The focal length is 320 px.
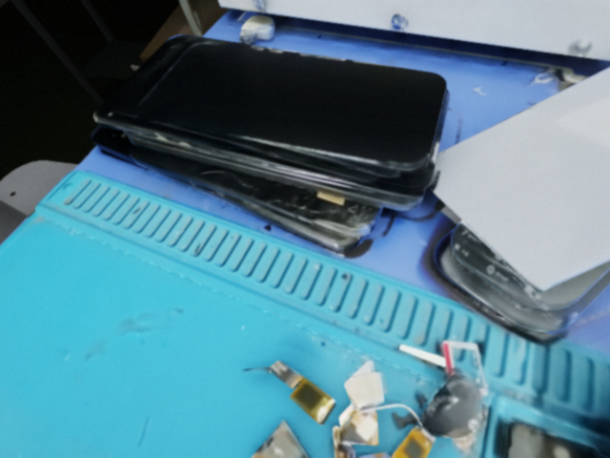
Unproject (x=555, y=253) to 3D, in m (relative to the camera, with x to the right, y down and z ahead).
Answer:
(0.067, 0.007, 0.081)

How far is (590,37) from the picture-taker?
0.14 m

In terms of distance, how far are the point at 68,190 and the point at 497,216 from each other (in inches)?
7.30

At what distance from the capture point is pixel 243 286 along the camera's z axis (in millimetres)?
122

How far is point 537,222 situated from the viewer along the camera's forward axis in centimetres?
8.9

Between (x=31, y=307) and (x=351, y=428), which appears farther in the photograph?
(x=31, y=307)

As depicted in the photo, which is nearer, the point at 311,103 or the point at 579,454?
the point at 579,454

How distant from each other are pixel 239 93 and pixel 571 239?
5.40 inches

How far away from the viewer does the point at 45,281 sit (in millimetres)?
138

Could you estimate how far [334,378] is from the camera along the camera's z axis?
0.337ft

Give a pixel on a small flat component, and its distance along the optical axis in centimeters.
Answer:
(353, 431), 9.1 centimeters

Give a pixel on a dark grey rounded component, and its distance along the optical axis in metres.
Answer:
(465, 402), 0.087 metres

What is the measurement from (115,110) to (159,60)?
0.04 m

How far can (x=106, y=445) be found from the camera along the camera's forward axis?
10.4 cm

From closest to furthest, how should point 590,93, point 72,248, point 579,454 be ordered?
1. point 579,454
2. point 590,93
3. point 72,248

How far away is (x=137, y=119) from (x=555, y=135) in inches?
6.66

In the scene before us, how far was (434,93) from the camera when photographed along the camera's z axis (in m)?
0.13

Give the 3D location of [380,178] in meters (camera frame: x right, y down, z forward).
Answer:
(0.029, -0.019, 0.117)

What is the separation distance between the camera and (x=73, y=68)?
4.327 feet
